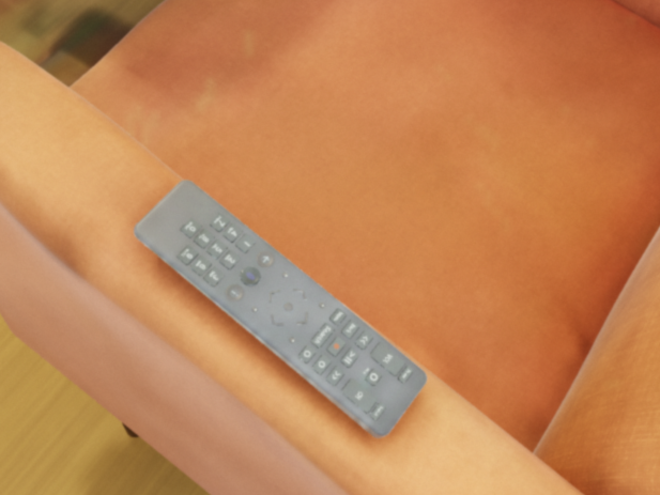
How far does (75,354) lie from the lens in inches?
29.60

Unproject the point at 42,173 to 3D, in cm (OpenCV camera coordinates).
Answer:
(-16.8, -4.3, 49.5)

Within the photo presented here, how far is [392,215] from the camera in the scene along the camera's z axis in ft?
2.454

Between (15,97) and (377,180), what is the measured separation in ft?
1.114

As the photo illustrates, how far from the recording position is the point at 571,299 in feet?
2.392

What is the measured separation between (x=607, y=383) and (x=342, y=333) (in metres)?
0.205

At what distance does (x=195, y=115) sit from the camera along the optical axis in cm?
77.8

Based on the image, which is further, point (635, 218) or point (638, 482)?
point (635, 218)

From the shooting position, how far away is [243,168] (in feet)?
2.484

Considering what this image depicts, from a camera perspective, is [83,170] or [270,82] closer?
[83,170]

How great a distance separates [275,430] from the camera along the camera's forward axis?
0.475 meters

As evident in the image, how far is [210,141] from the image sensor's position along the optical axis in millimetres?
767

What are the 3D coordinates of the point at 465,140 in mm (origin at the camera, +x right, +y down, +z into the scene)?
(127, -100, 793)

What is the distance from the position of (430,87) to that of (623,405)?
399mm

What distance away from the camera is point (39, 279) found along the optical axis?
2.025 ft

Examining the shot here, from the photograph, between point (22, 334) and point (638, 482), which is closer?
point (638, 482)

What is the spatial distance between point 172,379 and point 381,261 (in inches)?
9.21

